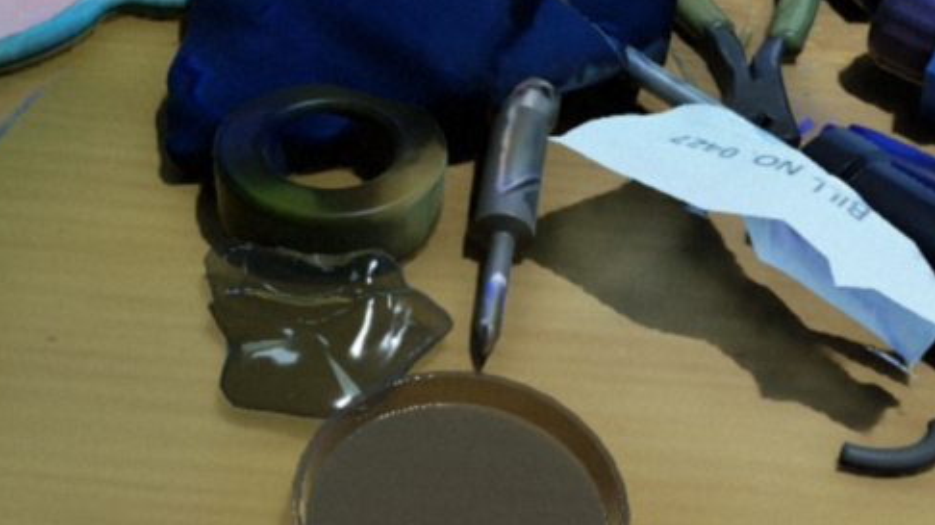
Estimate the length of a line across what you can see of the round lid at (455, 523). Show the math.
Actual span ≈ 5.1 cm
Opposite edges: (292, 523), (631, 523)
Span in the image = 631 - 292 = 339 px
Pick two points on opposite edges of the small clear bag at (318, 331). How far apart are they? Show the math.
Actual span ≈ 4.0 cm
Opposite edges: (215, 324), (440, 340)
Span in the image = sqrt((440 - 215)^2 + (340 - 324)^2) = 226 px
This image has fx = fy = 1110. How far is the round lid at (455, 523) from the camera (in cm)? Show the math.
Depth = focal length * actual span / span in the image = 1110 * 5.1 / 339 = 16.7 cm
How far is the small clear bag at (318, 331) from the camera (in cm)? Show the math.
Depth = focal length * actual span / span in the image = 1110 * 4.0 / 226 = 19.6 cm
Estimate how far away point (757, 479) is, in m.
0.185
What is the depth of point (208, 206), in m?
0.226
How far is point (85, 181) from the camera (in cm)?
23.0
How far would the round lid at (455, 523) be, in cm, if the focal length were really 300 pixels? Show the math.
Depth = focal length * actual span / span in the image = 300 * 5.1 / 339 = 4.5 cm
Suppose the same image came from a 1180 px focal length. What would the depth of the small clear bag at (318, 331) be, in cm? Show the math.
Depth = focal length * actual span / span in the image = 1180 * 4.0 / 226 = 20.9 cm
